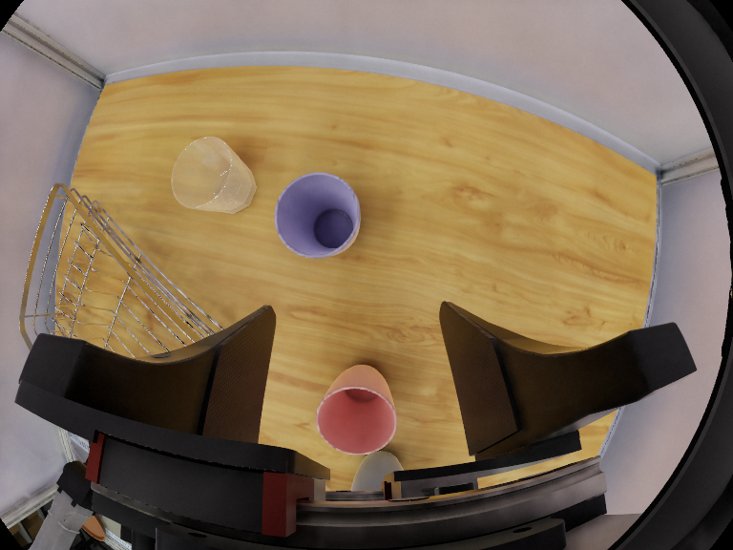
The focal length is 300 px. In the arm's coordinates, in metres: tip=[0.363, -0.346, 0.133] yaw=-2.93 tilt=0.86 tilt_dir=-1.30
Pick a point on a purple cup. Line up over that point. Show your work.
Purple cup: at (313, 216)
Going straight down, the gripper lands at: (371, 281)
Gap right in the image ~ -0.068 m
Gap up in the image ~ 0.079 m
Image right, in the arm's axes = (cos(yaw), sin(yaw)) = (cos(-2.93), sin(-2.93)) = (-0.978, -0.210)
Image up, in the arm's axes = (-sin(yaw), cos(yaw)) = (0.210, -0.978)
Move = gap right * image right + gap up * image up = -0.068 * (-0.978, -0.210) + 0.079 * (0.210, -0.978) = (0.083, -0.063) m
Target = tip + move = (0.363, -0.346) + (0.083, -0.063) = (0.446, -0.409) m
Distance to move = sqrt(0.083**2 + (-0.063)**2) = 0.104 m
Lined up before moving (within 0.02 m)? 0.104 >= 0.02, so no
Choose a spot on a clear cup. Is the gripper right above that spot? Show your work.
Clear cup: at (225, 173)
Going straight down, the gripper lands at: (371, 281)
Gap right in the image ~ -0.194 m
Gap up in the image ~ 0.148 m
Image right, in the arm's axes = (cos(yaw), sin(yaw)) = (cos(-2.93), sin(-2.93)) = (-0.978, -0.210)
Image up, in the arm's axes = (-sin(yaw), cos(yaw)) = (0.210, -0.978)
Move = gap right * image right + gap up * image up = -0.194 * (-0.978, -0.210) + 0.148 * (0.210, -0.978) = (0.221, -0.104) m
Target = tip + move = (0.363, -0.346) + (0.221, -0.104) = (0.584, -0.450) m
Distance to move = sqrt(0.221**2 + (-0.104)**2) = 0.244 m
Lined up (within 0.02 m)? 0.244 >= 0.02, so no
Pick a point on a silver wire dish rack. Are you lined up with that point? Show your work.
Silver wire dish rack: at (191, 333)
Going straight down, the gripper lands at: (371, 281)
Gap right in the image ~ -0.181 m
Gap up in the image ~ -0.047 m
Image right, in the arm's axes = (cos(yaw), sin(yaw)) = (cos(-2.93), sin(-2.93)) = (-0.978, -0.210)
Image up, in the arm's axes = (-sin(yaw), cos(yaw)) = (0.210, -0.978)
Move = gap right * image right + gap up * image up = -0.181 * (-0.978, -0.210) + (-0.047) * (0.210, -0.978) = (0.167, 0.084) m
Target = tip + move = (0.363, -0.346) + (0.167, 0.084) = (0.530, -0.262) m
Distance to move = sqrt(0.167**2 + 0.084**2) = 0.187 m
Lined up (within 0.02 m)? 0.187 >= 0.02, so no
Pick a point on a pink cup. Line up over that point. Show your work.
Pink cup: at (366, 413)
Going straight down, the gripper lands at: (371, 281)
Gap right in the image ~ -0.008 m
Gap up in the image ~ -0.161 m
Image right, in the arm's axes = (cos(yaw), sin(yaw)) = (cos(-2.93), sin(-2.93)) = (-0.978, -0.210)
Image up, in the arm's axes = (-sin(yaw), cos(yaw)) = (0.210, -0.978)
Move = gap right * image right + gap up * image up = -0.008 * (-0.978, -0.210) + (-0.161) * (0.210, -0.978) = (-0.026, 0.159) m
Target = tip + move = (0.363, -0.346) + (-0.026, 0.159) = (0.337, -0.187) m
Distance to move = sqrt((-0.026)**2 + 0.159**2) = 0.161 m
Lined up before moving (within 0.02 m)? 0.161 >= 0.02, so no
